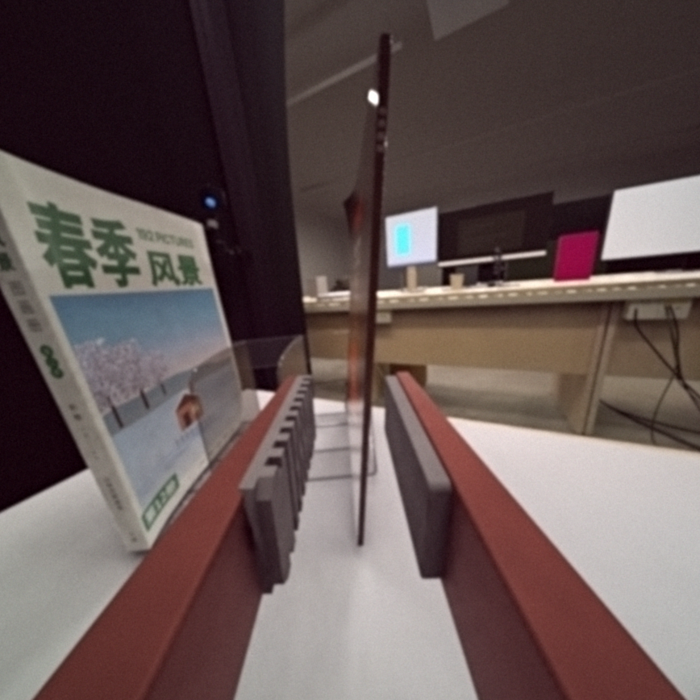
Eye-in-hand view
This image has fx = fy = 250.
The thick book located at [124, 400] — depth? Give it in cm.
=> 18.5
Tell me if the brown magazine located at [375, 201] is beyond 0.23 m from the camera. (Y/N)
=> N
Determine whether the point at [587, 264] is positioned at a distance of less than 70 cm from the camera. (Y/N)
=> N
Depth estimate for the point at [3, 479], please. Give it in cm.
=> 75.7
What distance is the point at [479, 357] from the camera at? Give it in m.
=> 1.401
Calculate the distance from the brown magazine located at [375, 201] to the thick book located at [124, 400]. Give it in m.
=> 0.218
